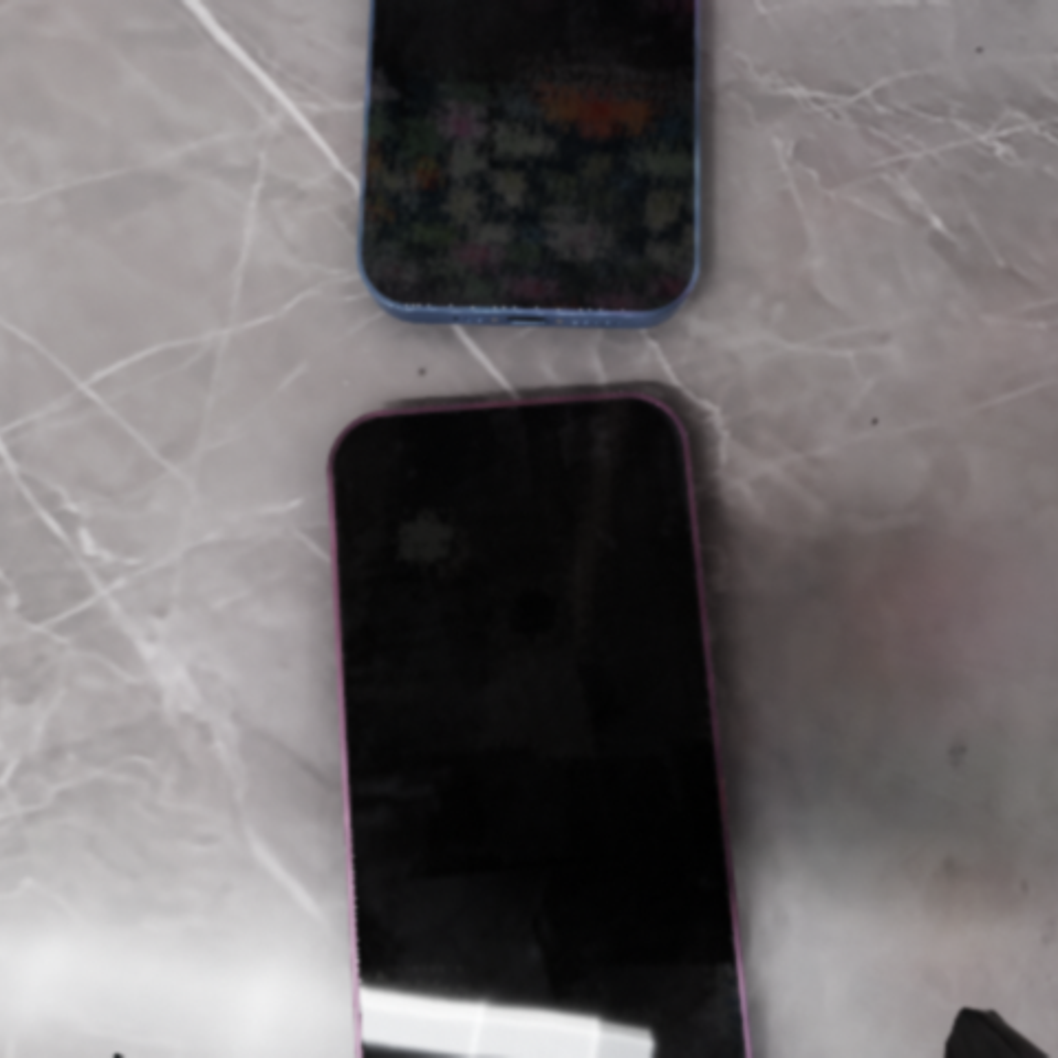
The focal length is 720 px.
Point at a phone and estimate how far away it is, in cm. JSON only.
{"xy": [569, 607], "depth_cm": 14.0}
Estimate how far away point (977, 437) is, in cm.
15.4
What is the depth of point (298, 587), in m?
0.149
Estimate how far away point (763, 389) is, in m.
0.155
